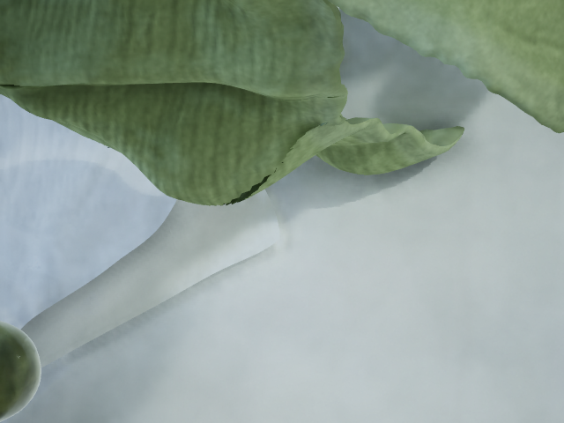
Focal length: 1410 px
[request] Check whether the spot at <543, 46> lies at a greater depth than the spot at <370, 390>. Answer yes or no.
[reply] no
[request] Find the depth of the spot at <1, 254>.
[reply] about 45.8 cm
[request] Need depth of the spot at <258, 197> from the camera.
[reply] about 44.6 cm
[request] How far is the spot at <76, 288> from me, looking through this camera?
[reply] about 44.7 cm
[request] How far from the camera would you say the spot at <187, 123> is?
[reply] about 34.6 cm
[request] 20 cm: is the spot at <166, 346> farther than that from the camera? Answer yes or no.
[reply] yes
